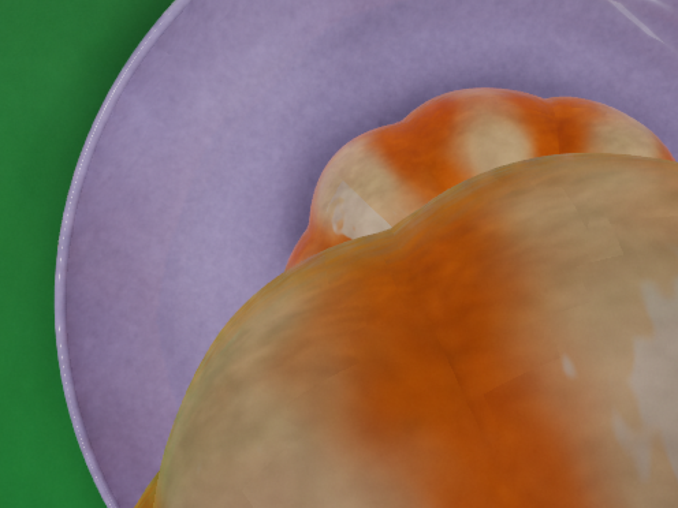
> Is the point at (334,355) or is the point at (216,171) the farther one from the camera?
I'd go with the point at (216,171).
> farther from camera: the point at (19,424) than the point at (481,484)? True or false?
true
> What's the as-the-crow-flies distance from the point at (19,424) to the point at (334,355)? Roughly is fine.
approx 0.19 meters
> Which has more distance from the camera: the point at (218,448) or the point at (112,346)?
My answer is the point at (112,346).
